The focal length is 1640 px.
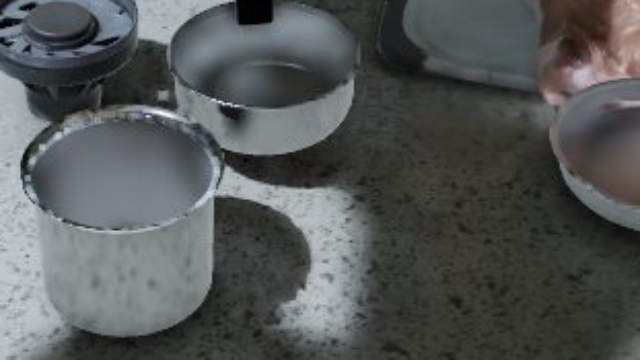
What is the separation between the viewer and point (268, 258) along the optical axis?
912 mm

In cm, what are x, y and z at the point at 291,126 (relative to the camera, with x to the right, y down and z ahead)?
(-1.6, -3.0, 92.0)

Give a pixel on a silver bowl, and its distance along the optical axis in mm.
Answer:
(254, 91), 987 mm

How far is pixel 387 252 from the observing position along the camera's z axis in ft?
3.015

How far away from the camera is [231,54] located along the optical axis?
1.004 m

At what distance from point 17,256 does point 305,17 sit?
0.741ft

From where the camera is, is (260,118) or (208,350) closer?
(208,350)

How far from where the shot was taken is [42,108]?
3.269 ft

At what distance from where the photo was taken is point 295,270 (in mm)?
905

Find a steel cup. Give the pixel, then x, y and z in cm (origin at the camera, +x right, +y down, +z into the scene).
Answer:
(151, 239), at (-8.4, 3.0, 81.8)

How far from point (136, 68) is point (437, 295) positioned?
274 millimetres

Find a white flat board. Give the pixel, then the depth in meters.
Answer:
[439,1], 1.105 meters

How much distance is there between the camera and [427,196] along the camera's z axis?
3.143 feet

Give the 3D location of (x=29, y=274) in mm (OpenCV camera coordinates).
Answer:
(-157, 51, 896)

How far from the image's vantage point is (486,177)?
97.3cm

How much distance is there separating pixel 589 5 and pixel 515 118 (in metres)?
0.093

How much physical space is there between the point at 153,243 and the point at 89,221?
105mm

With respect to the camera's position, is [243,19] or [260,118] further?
[243,19]

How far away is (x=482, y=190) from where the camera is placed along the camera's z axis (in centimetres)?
96.4
